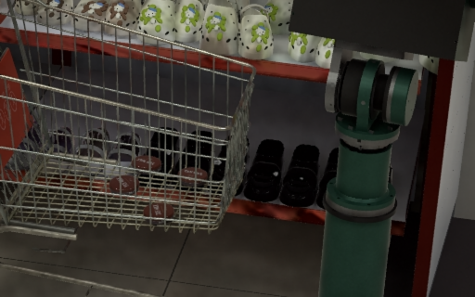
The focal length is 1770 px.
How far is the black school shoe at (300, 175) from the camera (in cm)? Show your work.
Physical size ≈ 7.8 cm
Endpoints: (285, 173), (318, 179)
Apparent size = √((318 - 285)² + (179 - 173)²) = 34 px
Depth = focal length × physical size / apparent size = 1770 × 7.8 / 34 = 406.1 cm
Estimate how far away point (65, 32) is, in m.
4.02
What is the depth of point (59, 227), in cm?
373.5
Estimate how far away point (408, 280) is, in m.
4.40
